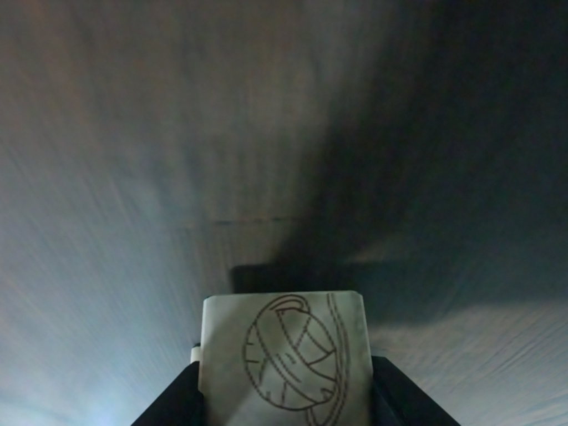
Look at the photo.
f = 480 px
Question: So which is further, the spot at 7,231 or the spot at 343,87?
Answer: The spot at 7,231, I'd say.

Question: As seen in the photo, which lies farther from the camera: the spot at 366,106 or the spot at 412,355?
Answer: That's the spot at 412,355.

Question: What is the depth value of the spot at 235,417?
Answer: Its depth is about 76 millimetres.

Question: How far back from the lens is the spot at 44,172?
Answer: About 69 millimetres from the camera.

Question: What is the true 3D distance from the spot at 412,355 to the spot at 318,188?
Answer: Best guess: 85 millimetres.

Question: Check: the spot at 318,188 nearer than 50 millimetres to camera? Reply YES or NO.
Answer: NO

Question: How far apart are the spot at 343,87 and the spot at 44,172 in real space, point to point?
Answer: That's roughly 44 millimetres.

